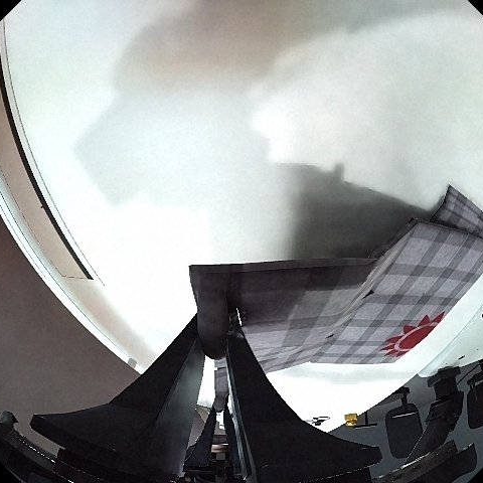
**Would the jaws have to travel up or down in the wrist-cam image to be aimed directly at the flat pinkish-brown rectangle seen at (18, 181)?**
Up

**Please estimate how far the flat pinkish-brown rectangle seen at (18, 181) lies ahead of the gripper tips along its pointing axis. Answer in inches. No need to be exact.**
5 inches

**I'm aiming for the flat pinkish-brown rectangle seen at (18, 181): left or right from here?**
Left

